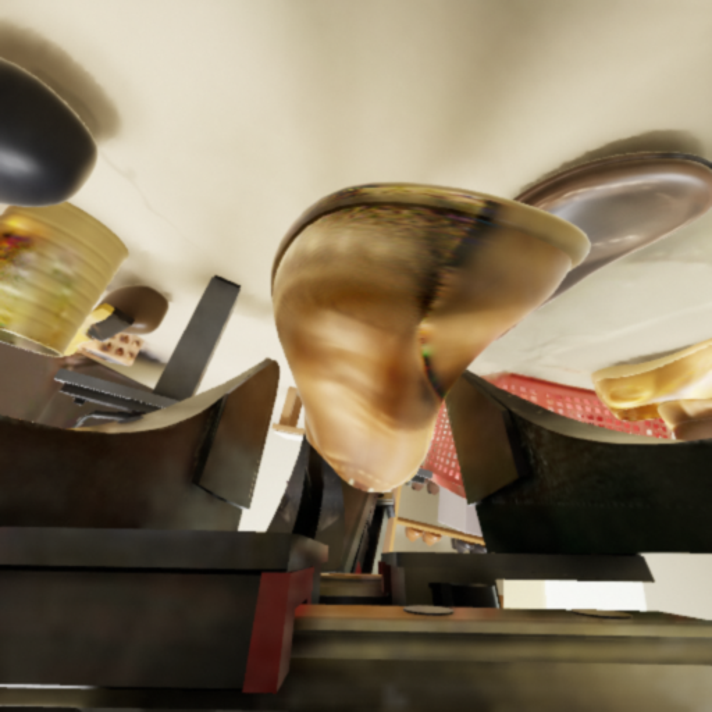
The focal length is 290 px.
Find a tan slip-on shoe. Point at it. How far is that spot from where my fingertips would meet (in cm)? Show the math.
Where the fingertips would meet: at (359, 359), depth ≈ 14.3 cm
Tan slip-on shoe: at (449, 278), depth ≈ 5.5 cm
Forward = object depth - fingertip depth = 5.5 - 14.3 = -8.8 cm
Right of the fingertips ≈ 1.6 cm
Down from the fingertips ≈ -1.6 cm
Straight-line distance = √(forward² + right² + down²) = √((-8.8)² + 1.6² + (-1.6)²) = 9.1 cm
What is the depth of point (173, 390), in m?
0.36
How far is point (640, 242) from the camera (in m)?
0.20
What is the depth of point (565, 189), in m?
0.19
